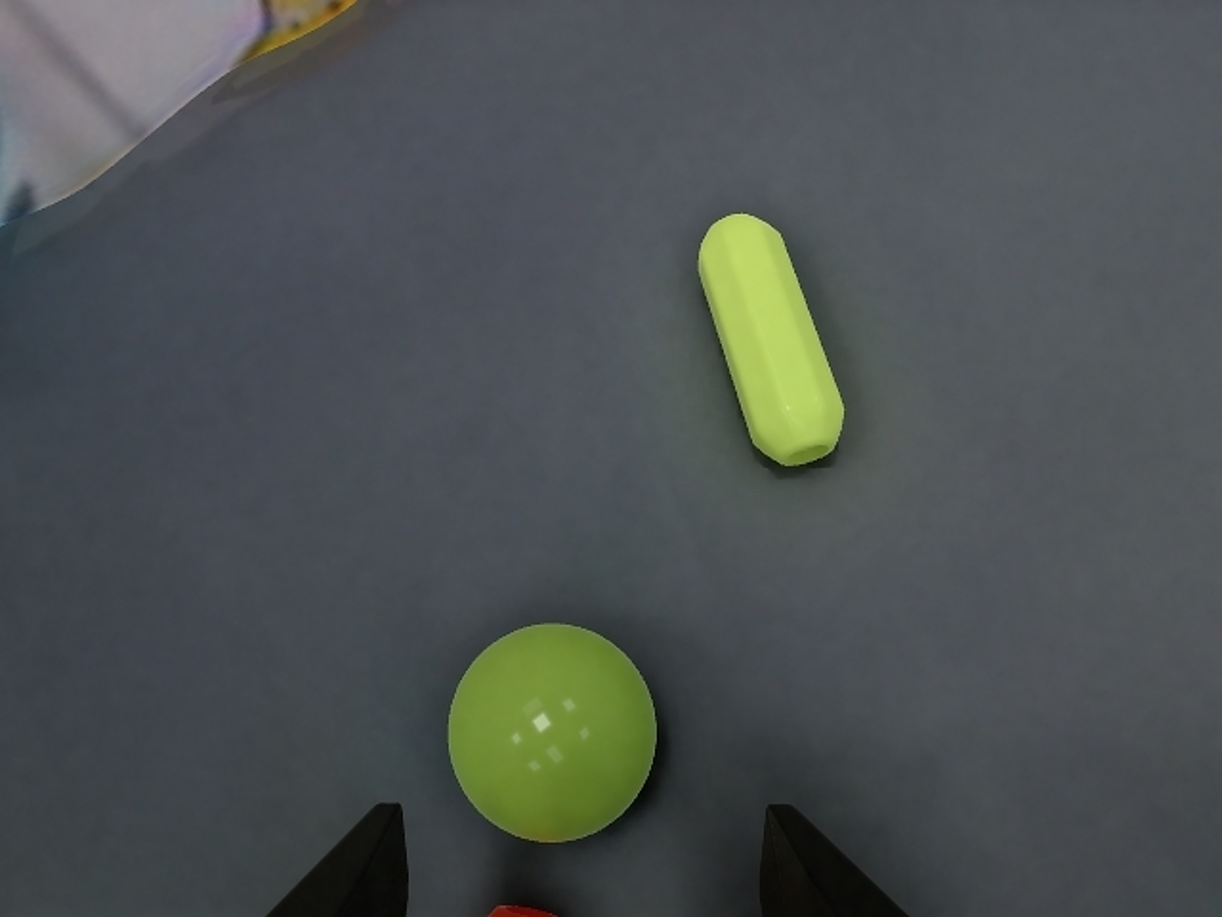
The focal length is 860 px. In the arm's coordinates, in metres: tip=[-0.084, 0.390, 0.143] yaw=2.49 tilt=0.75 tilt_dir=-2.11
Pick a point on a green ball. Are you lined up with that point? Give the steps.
Green ball: pixel (543, 709)
Where the gripper would land if lowered straight down: (611, 827)
Gap right in the picture ≈ -0.008 m
Gap up in the picture ≈ 0.018 m
Picture right, in the arm's axes = (cos(yaw), sin(yaw)) = (cos(2.49), sin(2.49)) = (-0.795, 0.606)
Picture up, in the arm's axes = (-sin(yaw), cos(yaw)) = (-0.606, -0.795)
Move = gap right × picture right + gap up × picture up = -0.008 × (-0.795, 0.606) + 0.018 × (-0.606, -0.795) = (-0.005, -0.019) m
New position = tip + move = (-0.084, 0.390) + (-0.005, -0.019) = (-0.089, 0.371) m
Length of the move = √((-0.005)² + (-0.019)²) = 0.01965 m
Lined up (within 0.02 m)? 0.01965 < 0.02, so yes
